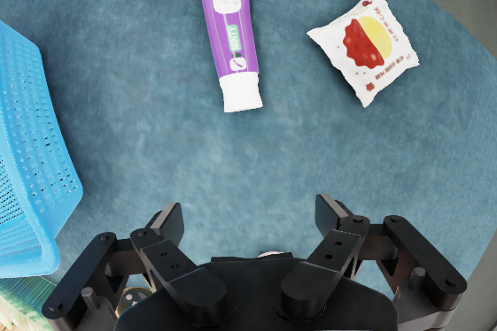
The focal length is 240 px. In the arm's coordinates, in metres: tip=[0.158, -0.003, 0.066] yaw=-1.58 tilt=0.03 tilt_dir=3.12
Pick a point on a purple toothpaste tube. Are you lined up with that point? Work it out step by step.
Purple toothpaste tube: at (224, 6)
Where the gripper would land: (246, 173)
Error right in the picture ≈ -0.010 m
Error up in the picture ≈ 0.151 m
Picture right, in the arm's axes = (cos(yaw), sin(yaw)) = (cos(-1.58), sin(-1.58)) = (-0.009, -1.000)
Picture up, in the arm's axes = (-sin(yaw), cos(yaw)) = (1.000, -0.009)
Move = error right * picture right + error up * picture up = -0.010 * (-0.009, -1.000) + 0.151 * (1.000, -0.009) = (0.151, 0.009) m
Goal = tip + move = (0.158, -0.003) + (0.151, 0.009) = (0.309, 0.006) m
Length of the move = sqrt(0.151^2 + 0.009^2) = 0.151 m
Lined up (within 0.02 m)? 0.151 >= 0.02, so no
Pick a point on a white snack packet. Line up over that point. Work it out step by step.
White snack packet: at (374, 41)
Where the gripper would land: (246, 173)
Error right in the picture ≈ 0.124 m
Error up in the picture ≈ 0.123 m
Picture right, in the arm's axes = (cos(yaw), sin(yaw)) = (cos(-1.58), sin(-1.58)) = (-0.009, -1.000)
Picture up, in the arm's axes = (-sin(yaw), cos(yaw)) = (1.000, -0.009)
Move = error right * picture right + error up * picture up = 0.124 * (-0.009, -1.000) + 0.123 * (1.000, -0.009) = (0.122, -0.125) m
Goal = tip + move = (0.158, -0.003) + (0.122, -0.125) = (0.280, -0.128) m
Length of the move = sqrt(0.122^2 + (-0.125)^2) = 0.175 m
Lined up before the move (within 0.02 m)? 0.175 >= 0.02, so no
